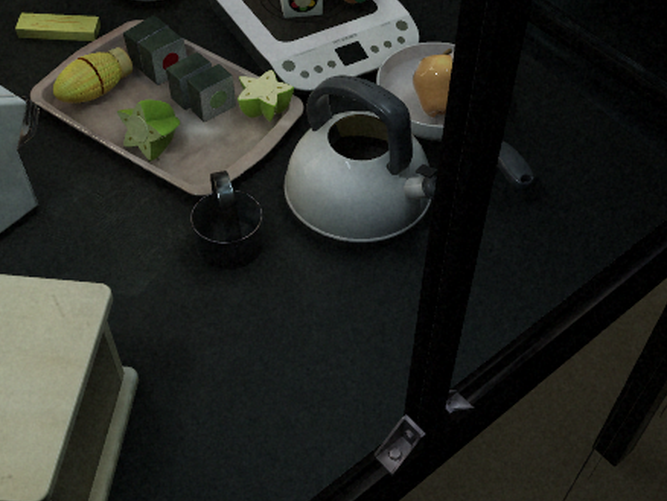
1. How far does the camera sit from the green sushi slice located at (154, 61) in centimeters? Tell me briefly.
About 84.9 cm from the camera.
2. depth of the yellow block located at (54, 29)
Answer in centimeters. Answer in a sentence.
The camera is 90.7 cm from the yellow block located at (54, 29).
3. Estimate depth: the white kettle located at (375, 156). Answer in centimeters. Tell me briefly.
Approximately 81.7 cm.
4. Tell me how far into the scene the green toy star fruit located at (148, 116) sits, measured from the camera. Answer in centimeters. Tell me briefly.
About 79.0 cm from the camera.
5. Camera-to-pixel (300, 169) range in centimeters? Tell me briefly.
Somewhere near 74.1 cm.
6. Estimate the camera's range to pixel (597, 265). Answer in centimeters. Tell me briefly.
Depth: 74.4 cm.
